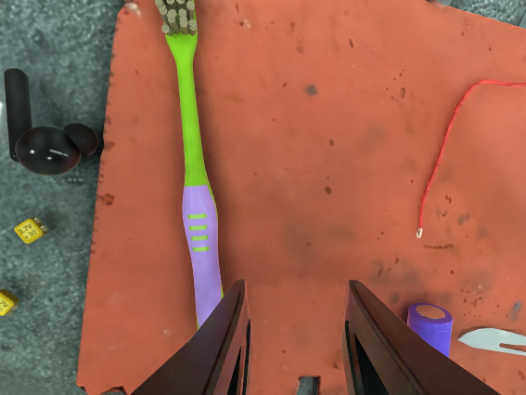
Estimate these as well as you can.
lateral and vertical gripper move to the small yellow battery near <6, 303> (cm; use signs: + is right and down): [-11.8, +2.3]
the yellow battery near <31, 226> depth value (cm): 12.2
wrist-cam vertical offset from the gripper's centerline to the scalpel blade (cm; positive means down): +5.9
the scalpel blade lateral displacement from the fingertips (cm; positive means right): +9.2
